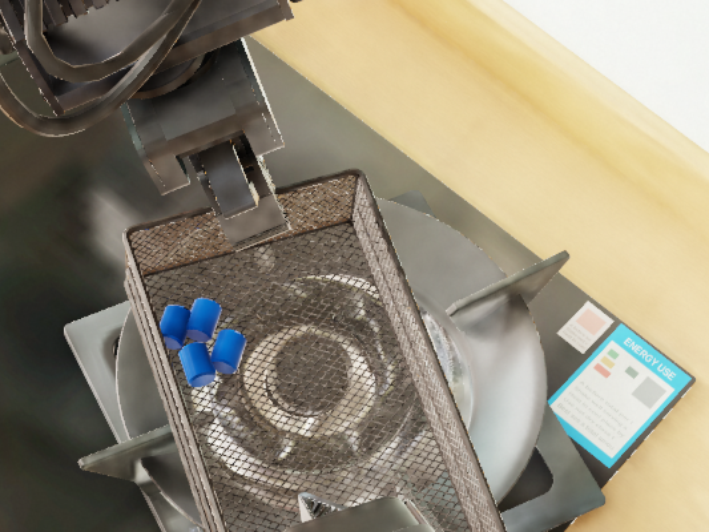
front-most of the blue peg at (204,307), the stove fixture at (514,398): blue peg
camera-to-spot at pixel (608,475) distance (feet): 4
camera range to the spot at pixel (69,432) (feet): 4
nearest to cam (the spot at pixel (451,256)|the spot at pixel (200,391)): spot at pixel (200,391)
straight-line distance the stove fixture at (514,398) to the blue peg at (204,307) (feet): 1
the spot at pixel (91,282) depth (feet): 4
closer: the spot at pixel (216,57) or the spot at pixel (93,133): spot at pixel (216,57)
